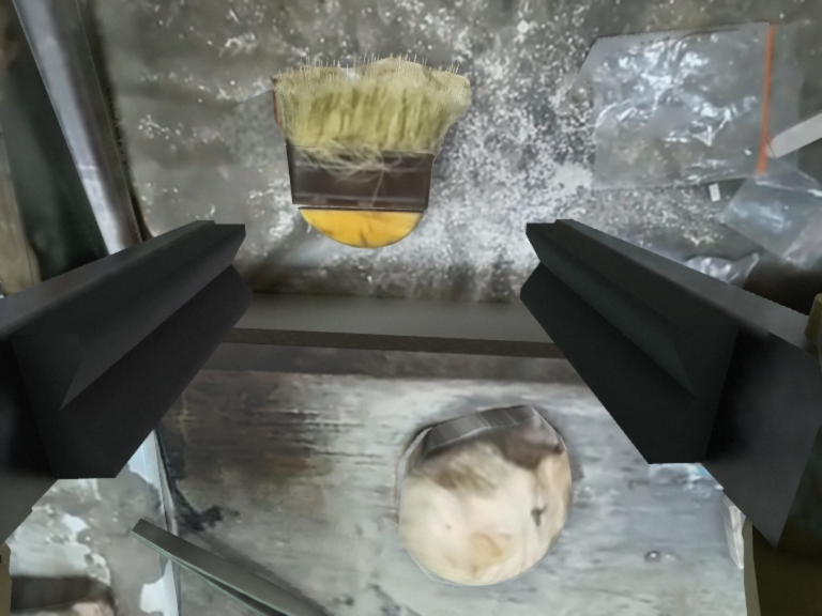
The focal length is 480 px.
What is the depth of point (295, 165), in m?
0.243
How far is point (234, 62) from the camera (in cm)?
24.9
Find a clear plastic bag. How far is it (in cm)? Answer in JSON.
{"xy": [613, 106], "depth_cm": 23.9}
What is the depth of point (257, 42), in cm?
24.5
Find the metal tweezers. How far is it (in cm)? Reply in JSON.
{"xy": [275, 602], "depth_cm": 19.4}
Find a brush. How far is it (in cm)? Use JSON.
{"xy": [341, 136], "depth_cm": 23.9}
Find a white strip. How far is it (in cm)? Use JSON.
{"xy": [800, 132], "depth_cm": 23.6}
